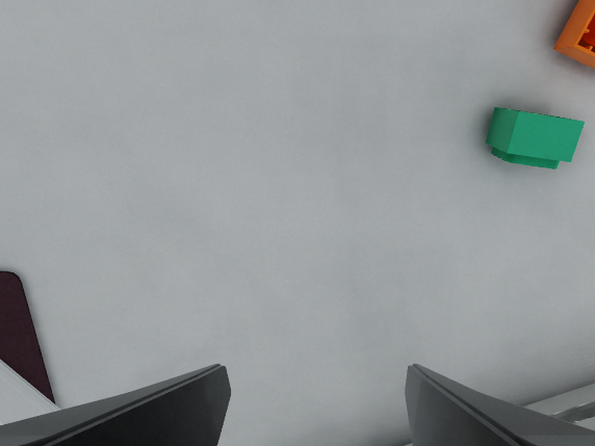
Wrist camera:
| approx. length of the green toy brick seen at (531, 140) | 4.3 cm. |
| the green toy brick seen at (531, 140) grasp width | 2.4 cm. |
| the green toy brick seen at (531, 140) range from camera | 19.1 cm. |
